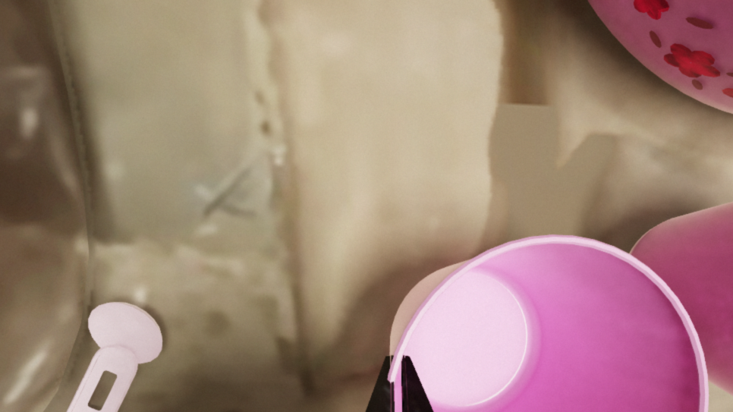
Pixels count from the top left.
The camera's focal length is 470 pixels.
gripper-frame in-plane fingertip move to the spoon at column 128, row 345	left: 9 cm; down: 3 cm
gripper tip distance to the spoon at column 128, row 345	11 cm
